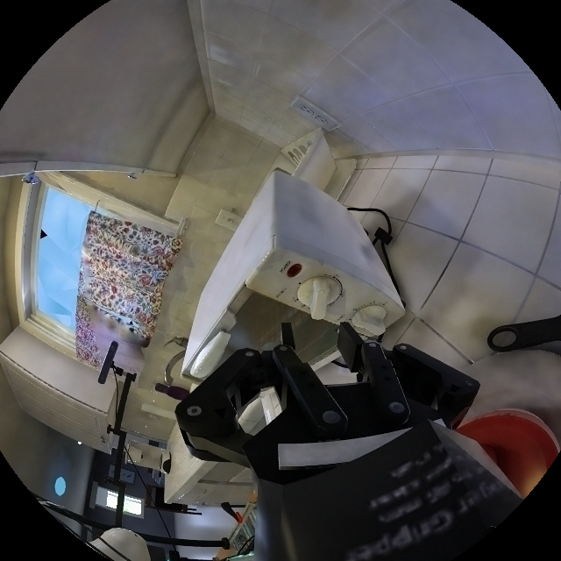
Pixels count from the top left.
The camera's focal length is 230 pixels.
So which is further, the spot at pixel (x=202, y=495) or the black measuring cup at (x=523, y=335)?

Of the two, the spot at pixel (x=202, y=495) and the black measuring cup at (x=523, y=335), the farther is the spot at pixel (x=202, y=495).

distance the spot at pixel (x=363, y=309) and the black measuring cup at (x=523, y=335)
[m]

The distance from the spot at pixel (x=363, y=309) to the black measuring cup at (x=523, y=335) is 0.162 meters.

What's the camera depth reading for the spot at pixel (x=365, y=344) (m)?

In this image, the depth of the spot at pixel (x=365, y=344) is roughly 0.122 meters.

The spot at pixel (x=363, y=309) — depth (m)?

The spot at pixel (x=363, y=309) sits 0.223 meters from the camera.

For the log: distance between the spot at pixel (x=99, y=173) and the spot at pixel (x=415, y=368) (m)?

The estimated distance from the spot at pixel (x=415, y=368) to the spot at pixel (x=99, y=173) is 1.173 meters.

